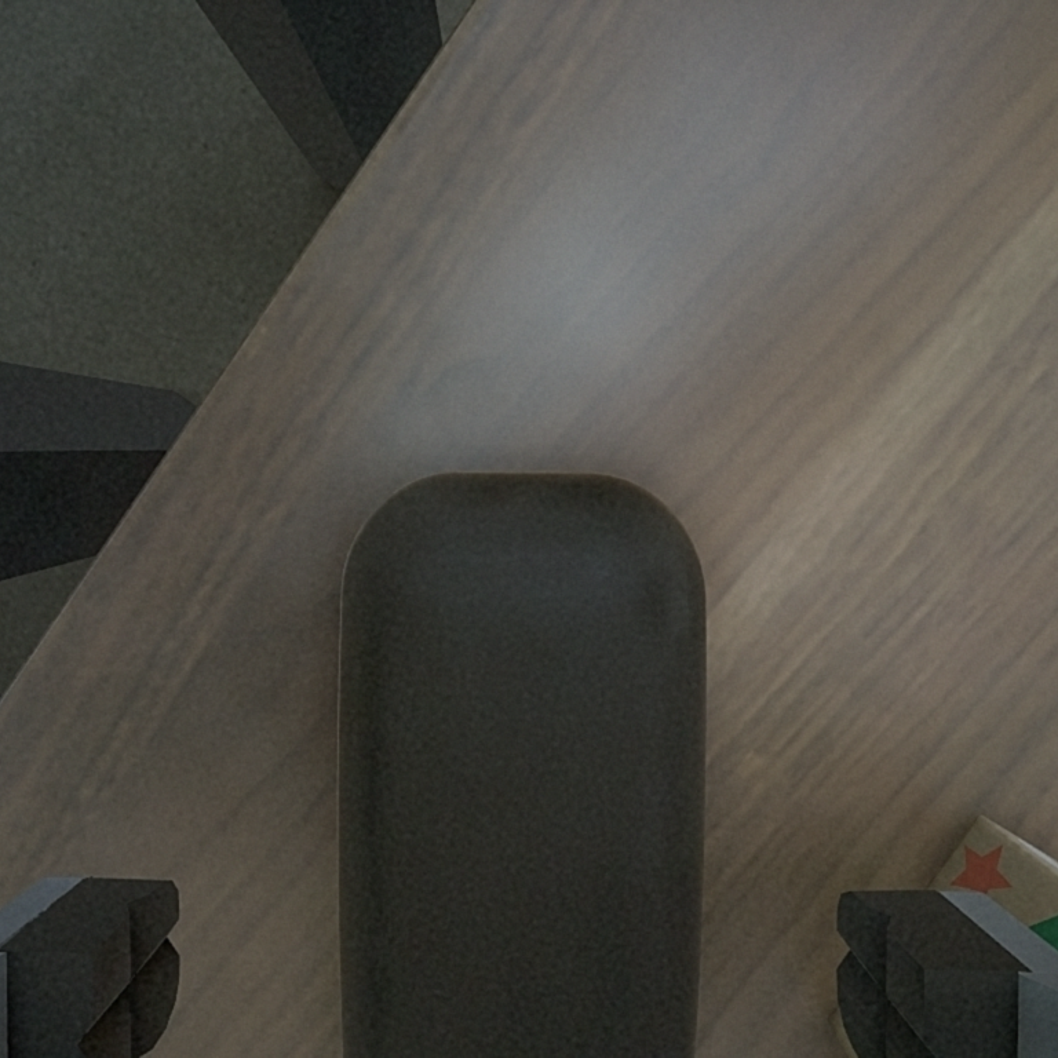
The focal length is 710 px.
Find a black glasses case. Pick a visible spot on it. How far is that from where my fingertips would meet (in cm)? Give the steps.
Where the fingertips would meet: at (503, 936), depth ≈ 8.5 cm
Black glasses case: at (572, 606), depth ≈ 10.7 cm
Ahead = object depth − fingertip depth = 10.7 − 8.5 = 2.2 cm
Right of the fingertips ≈ 1.1 cm
Down from the fingertips ≈ -3.7 cm
Total distance = √(ahead² + right² + down²) = √(2.2² + 1.1² + (-3.7)²) = 4.4 cm
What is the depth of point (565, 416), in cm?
14.1
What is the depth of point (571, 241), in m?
0.14
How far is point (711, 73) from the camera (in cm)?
13.3
